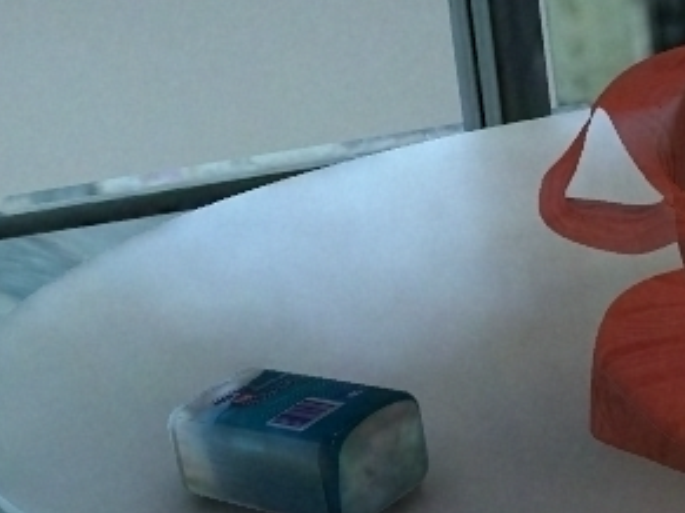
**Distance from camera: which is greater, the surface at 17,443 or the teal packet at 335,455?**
The surface at 17,443

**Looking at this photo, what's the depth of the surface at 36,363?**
86.2 centimetres

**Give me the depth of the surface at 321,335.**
83.2 centimetres

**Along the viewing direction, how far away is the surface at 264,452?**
59.5 centimetres

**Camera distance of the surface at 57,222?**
194.7 centimetres

